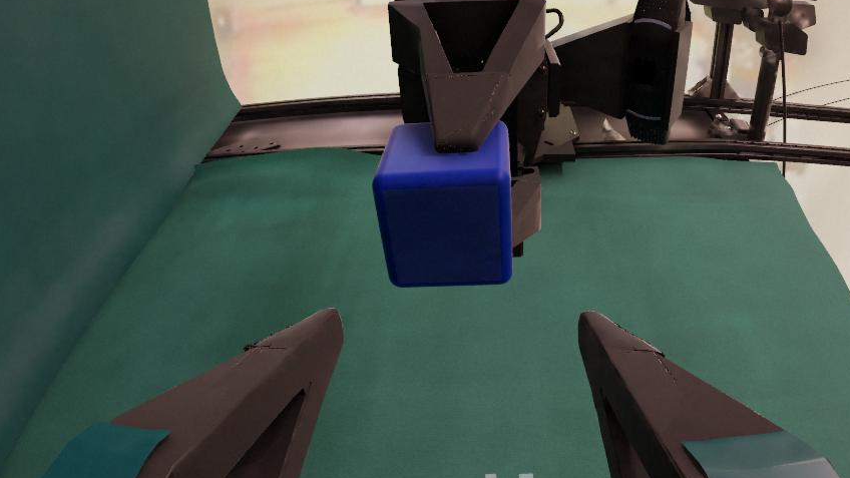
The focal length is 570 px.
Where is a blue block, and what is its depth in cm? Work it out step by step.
Pixel: (420, 215)
Edges: (375, 206), (511, 202)
Size in pixels = √((511 - 375)² + (206 - 202)²) = 136 px
Actual size ≈ 3.9 cm
Depth = focal length × actual size / size in pixels = 570 × 3.9 / 136 = 16.3 cm
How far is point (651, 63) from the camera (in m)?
0.30
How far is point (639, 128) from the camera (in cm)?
30.8
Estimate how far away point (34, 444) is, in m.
0.32
